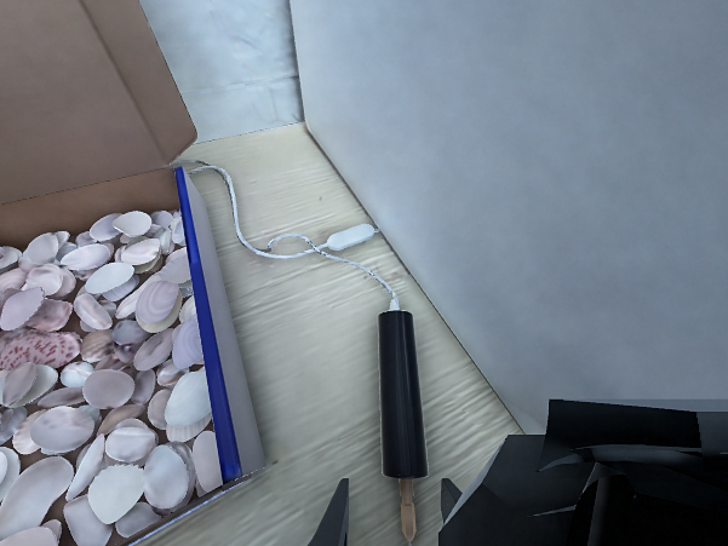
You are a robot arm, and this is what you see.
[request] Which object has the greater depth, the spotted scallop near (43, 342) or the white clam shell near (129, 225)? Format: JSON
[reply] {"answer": "white clam shell"}
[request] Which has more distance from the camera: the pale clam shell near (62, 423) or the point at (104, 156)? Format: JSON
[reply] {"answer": "point at (104, 156)"}
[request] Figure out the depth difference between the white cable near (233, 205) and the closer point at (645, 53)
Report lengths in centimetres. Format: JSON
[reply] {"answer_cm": 17.0}
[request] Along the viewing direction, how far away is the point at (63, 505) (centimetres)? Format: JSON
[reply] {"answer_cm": 13.3}
